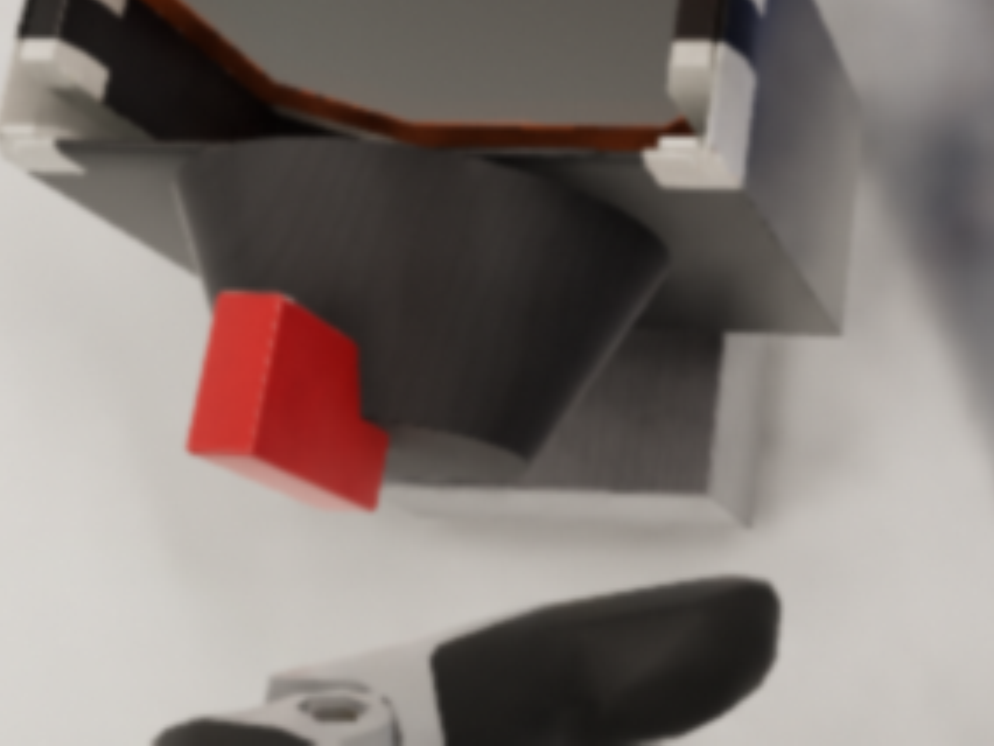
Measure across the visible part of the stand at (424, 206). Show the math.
Physical span ≈ 15.1 cm
Edges: (84, 206), (854, 206)
Span in the image = 854 − 84 = 770 px
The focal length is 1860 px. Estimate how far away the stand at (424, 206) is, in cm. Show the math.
Depth = focal length × physical span / span in the image = 1860 × 15.1 / 770 = 36.5 cm
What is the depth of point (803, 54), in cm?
35.1
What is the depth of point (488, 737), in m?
0.121
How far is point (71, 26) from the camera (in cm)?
33.9
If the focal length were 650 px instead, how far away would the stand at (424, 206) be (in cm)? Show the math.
Depth = focal length × physical span / span in the image = 650 × 15.1 / 770 = 12.7 cm
